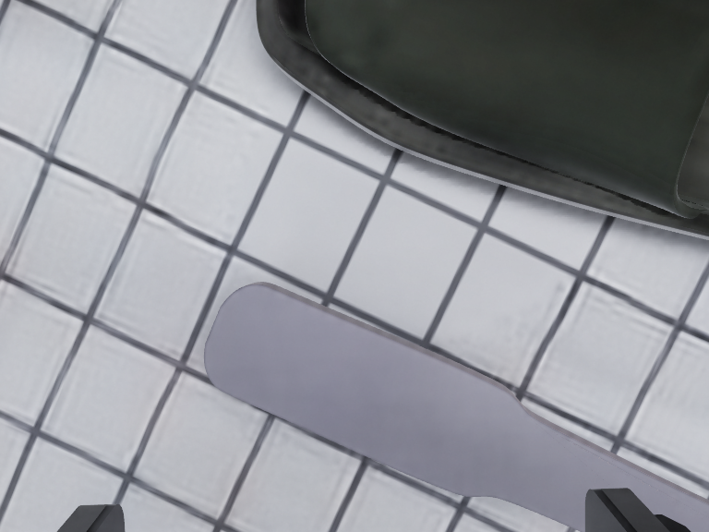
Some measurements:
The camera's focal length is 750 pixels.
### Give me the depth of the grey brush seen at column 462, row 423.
23.0 cm

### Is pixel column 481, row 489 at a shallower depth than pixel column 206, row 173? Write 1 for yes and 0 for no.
1

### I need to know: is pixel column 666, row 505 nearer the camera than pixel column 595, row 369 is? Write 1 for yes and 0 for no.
1

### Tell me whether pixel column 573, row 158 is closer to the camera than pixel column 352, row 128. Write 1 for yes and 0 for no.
1

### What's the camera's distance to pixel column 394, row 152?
26.7 cm

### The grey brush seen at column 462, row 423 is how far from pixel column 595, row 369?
6.5 cm

